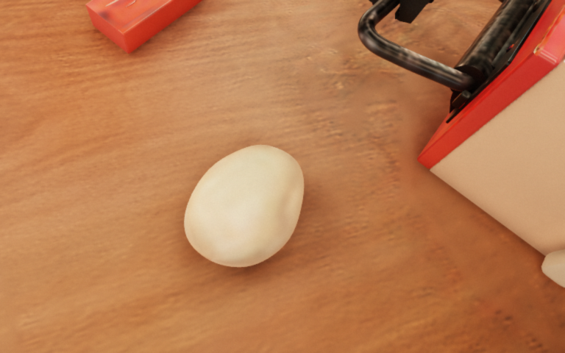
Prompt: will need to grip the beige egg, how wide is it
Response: I'd estimate 1.7 in.

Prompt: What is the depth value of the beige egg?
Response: About 5.4 in from the camera.

